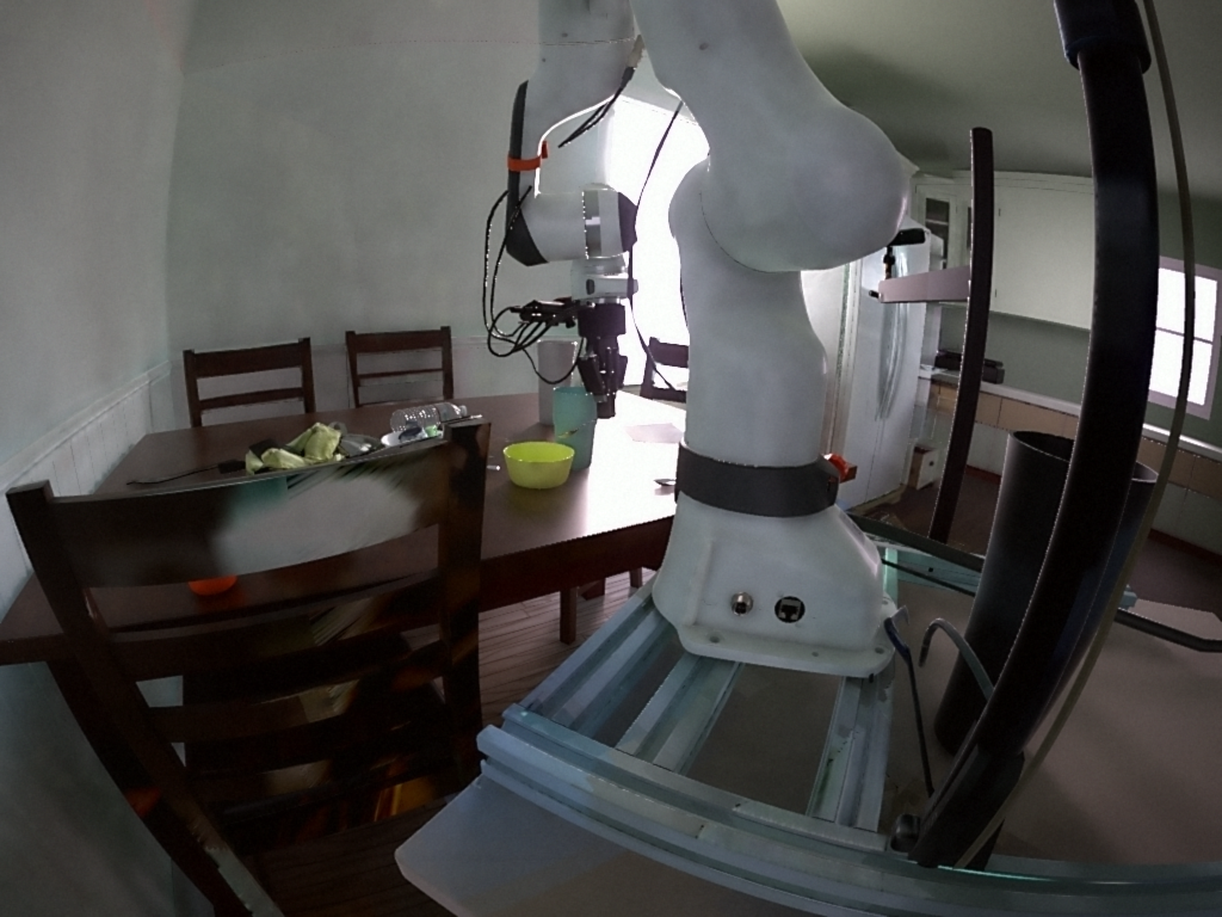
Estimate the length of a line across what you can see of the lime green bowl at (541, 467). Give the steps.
Physical size ≈ 10.6 cm
Opposite edges: (507, 465), (571, 465)
Size in the image = 571 - 507 = 64 px
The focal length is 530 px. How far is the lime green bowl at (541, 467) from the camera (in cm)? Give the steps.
Distance from the camera = focal length * physical size / size in the image = 530 * 10.6 / 64 = 87.8 cm
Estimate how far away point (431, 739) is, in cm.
59.1
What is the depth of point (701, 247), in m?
0.379
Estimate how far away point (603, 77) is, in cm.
47.4
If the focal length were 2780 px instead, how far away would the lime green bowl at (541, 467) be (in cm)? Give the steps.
Distance from the camera = focal length * physical size / size in the image = 2780 * 10.6 / 64 = 460.4 cm
